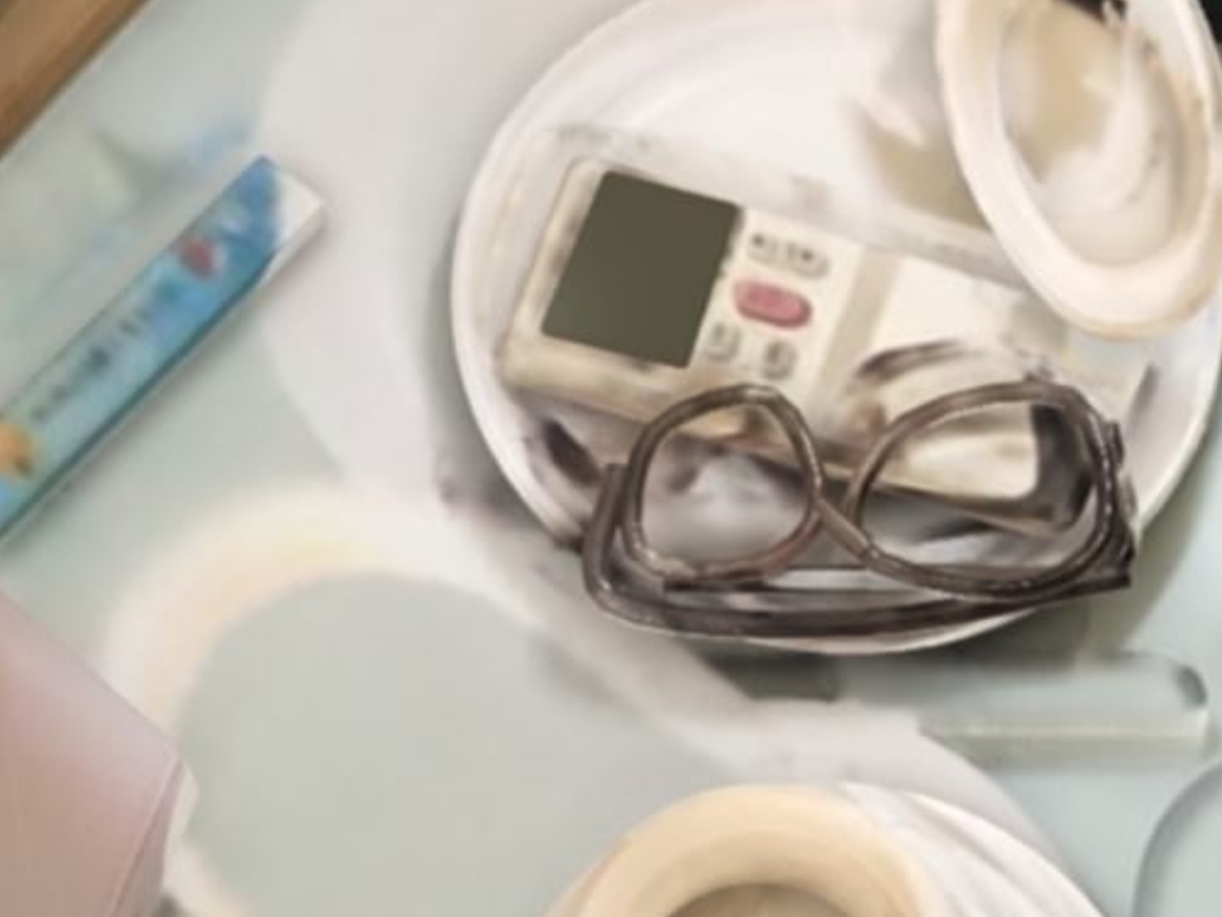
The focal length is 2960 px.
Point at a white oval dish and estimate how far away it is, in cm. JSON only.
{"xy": [1074, 64], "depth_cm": 73.5}
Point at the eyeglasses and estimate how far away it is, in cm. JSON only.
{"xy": [1052, 584], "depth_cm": 67.9}
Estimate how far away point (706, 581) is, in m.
0.679
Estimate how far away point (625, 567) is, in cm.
68.9
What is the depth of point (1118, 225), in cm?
72.0
